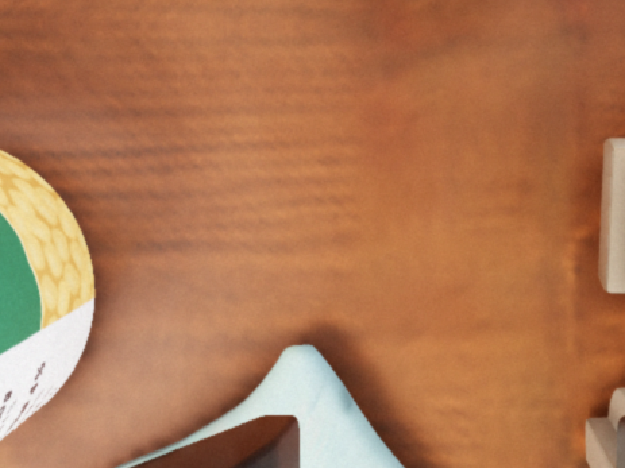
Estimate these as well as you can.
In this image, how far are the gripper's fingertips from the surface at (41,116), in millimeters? 122 millimeters away.
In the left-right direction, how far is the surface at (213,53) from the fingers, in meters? Estimate: 0.047 meters left.
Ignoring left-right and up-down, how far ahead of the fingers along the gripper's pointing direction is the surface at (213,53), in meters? 0.082 meters ahead.
